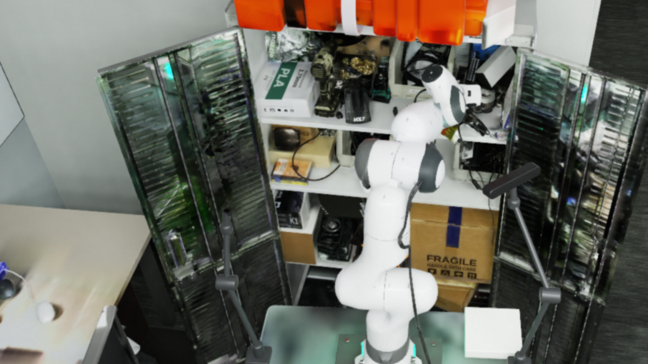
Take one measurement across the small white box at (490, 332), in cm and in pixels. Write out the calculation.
Real size ≈ 16.5 cm
Edges: (464, 332), (521, 332)
Apparent size = 521 − 464 = 57 px
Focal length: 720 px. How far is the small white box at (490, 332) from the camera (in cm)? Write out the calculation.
Depth = focal length × real size / apparent size = 720 × 16.5 / 57 = 208.4 cm
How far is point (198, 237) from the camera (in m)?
2.533
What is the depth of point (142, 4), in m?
2.752
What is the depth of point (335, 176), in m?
2.671
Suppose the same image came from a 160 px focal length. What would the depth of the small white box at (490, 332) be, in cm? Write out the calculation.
Depth = focal length × real size / apparent size = 160 × 16.5 / 57 = 46.3 cm
